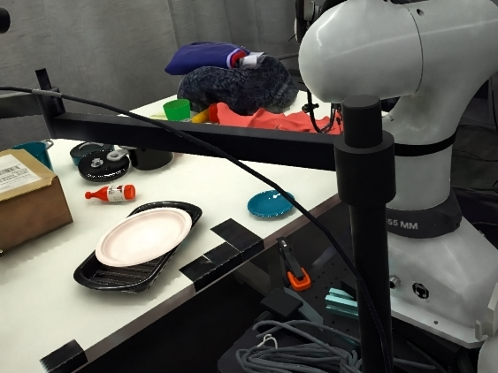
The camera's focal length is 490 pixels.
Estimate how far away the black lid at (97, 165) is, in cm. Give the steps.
Physical span ≈ 12.3 cm
Opposite edges: (77, 167), (129, 164)
Span in the image = √((129 - 77)² + (167 - 164)²) = 52 px
Distance from the camera = focal length × physical span / span in the image = 490 × 12.3 / 52 = 115.9 cm
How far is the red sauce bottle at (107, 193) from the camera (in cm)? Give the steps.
Physical span ≈ 11.2 cm
Opposite edges: (84, 195), (135, 191)
Span in the image = √((135 - 84)² + (195 - 191)²) = 51 px
Distance from the camera = focal length × physical span / span in the image = 490 × 11.2 / 51 = 107.6 cm
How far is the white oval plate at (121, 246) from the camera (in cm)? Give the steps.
Physical span ≈ 17.4 cm
Opposite edges: (96, 257), (189, 217)
Span in the image = √((189 - 96)² + (257 - 217)²) = 101 px
Distance from the camera = focal length × physical span / span in the image = 490 × 17.4 / 101 = 84.4 cm
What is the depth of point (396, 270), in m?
0.646
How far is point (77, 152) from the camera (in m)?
1.309
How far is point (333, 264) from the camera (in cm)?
81.8
